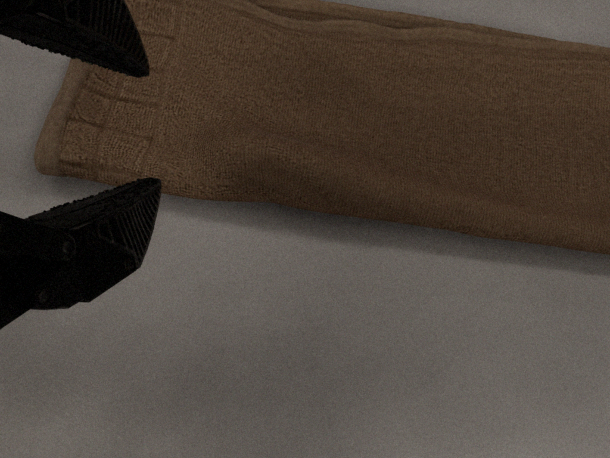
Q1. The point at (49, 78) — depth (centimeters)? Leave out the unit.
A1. 28.4

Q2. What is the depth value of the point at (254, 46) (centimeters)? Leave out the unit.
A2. 28.3

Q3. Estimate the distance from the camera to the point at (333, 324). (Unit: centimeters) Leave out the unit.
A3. 25.9

